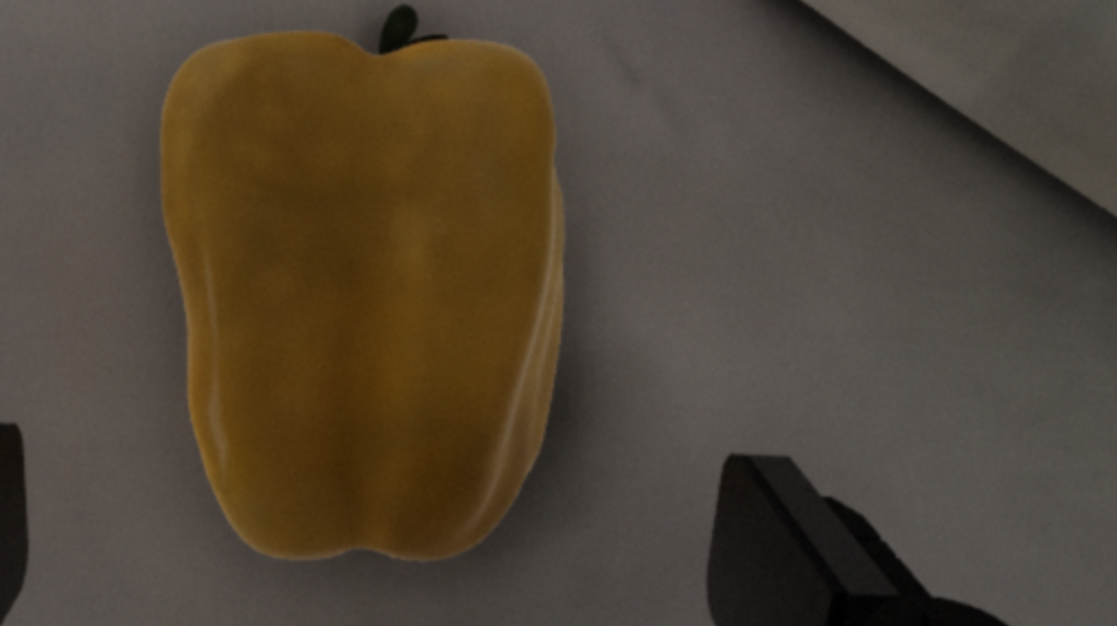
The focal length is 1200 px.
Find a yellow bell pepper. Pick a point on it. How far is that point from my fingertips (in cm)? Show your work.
Where the fingertips would meet: at (375, 490), depth ≈ 15.4 cm
Yellow bell pepper: at (336, 381), depth ≈ 18.8 cm
Ahead = object depth - fingertip depth = 18.8 - 15.4 = 3.4 cm
Right of the fingertips ≈ -0.8 cm
Down from the fingertips ≈ -1.4 cm
Straight-line distance = √(ahead² + right² + down²) = √(3.4² + (-0.8)² + (-1.4)²) = 3.8 cm
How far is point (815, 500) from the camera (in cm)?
13.3
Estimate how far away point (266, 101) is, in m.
0.18
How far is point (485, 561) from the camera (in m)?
0.25
